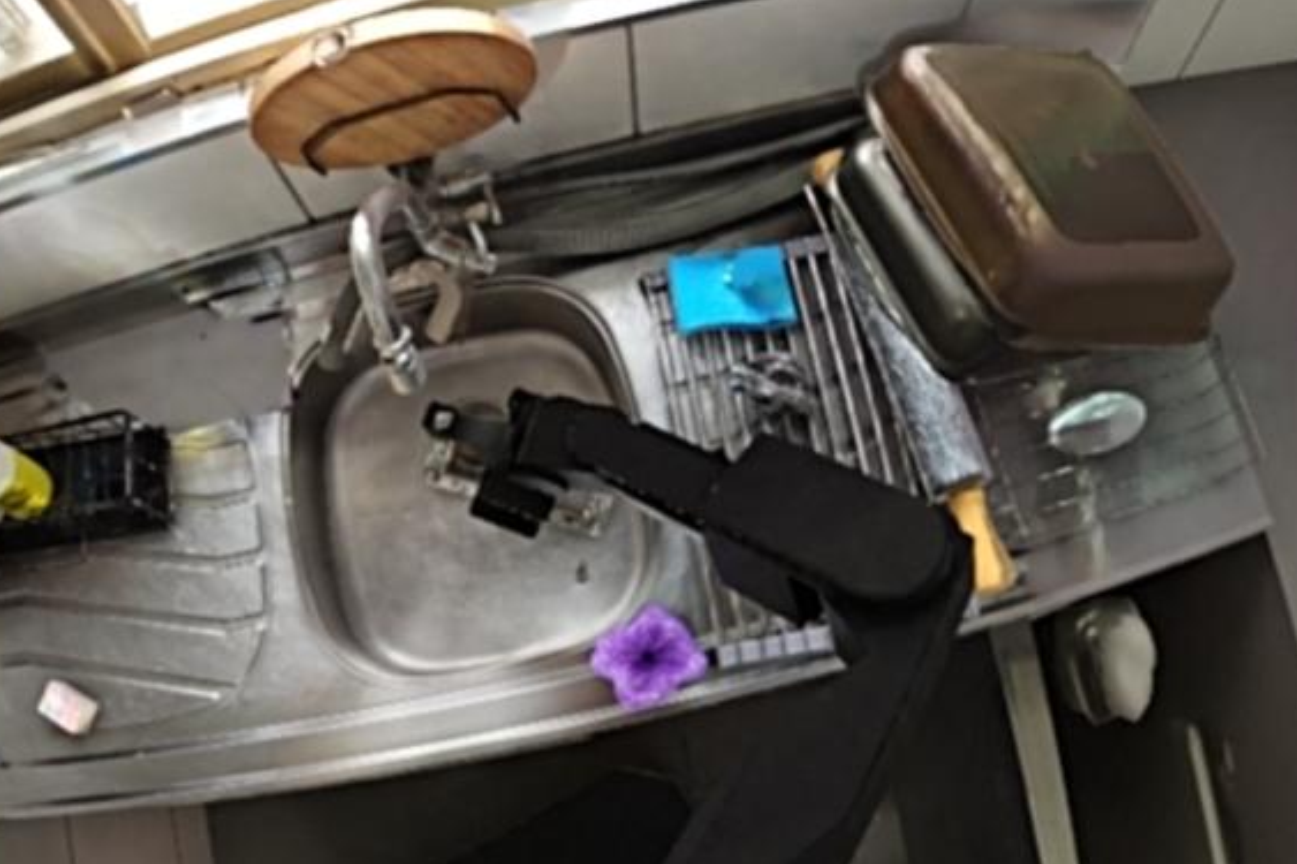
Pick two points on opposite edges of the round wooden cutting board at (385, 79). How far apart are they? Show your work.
Physical size ≈ 21.7 cm
Endpoints: (246, 118), (529, 40)
Size in the image = √((529 - 246)² + (118 - 40)²) = 294 px
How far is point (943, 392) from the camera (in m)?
0.773
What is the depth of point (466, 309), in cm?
100.7
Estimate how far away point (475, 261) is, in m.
0.863
